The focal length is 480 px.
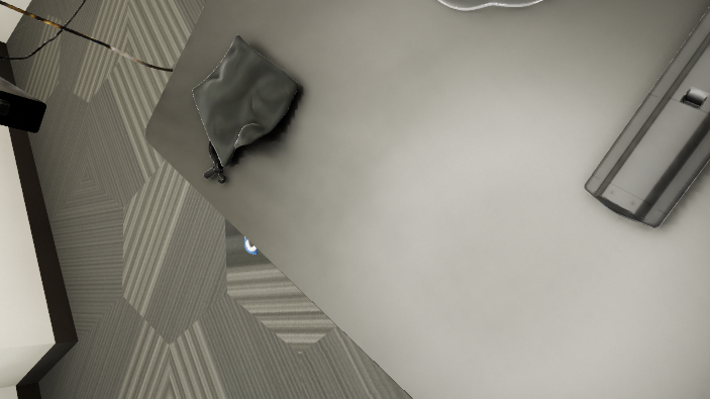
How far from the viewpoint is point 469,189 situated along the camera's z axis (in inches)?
14.46

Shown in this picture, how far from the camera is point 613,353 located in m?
0.304

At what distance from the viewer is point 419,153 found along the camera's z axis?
0.393 m

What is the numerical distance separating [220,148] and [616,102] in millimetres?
360

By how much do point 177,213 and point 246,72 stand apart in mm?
1526

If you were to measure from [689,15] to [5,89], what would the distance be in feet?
1.406

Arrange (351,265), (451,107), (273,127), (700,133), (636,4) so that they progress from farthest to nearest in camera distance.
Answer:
(273,127) > (351,265) > (451,107) > (636,4) > (700,133)

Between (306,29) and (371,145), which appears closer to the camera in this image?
(371,145)

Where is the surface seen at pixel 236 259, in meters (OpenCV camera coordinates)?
(-0.412, 0.208, 1.670)

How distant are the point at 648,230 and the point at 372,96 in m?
0.236

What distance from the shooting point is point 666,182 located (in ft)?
0.941

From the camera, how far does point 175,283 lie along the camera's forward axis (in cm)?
182.9

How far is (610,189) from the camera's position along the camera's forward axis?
297mm

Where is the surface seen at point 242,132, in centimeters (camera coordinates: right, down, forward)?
(-10.8, -6.4, 46.3)

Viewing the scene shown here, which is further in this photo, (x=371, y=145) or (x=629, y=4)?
(x=371, y=145)

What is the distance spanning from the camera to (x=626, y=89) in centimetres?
32.0

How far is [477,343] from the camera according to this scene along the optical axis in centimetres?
34.8

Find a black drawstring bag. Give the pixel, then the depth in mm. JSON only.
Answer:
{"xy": [248, 112], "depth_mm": 475}
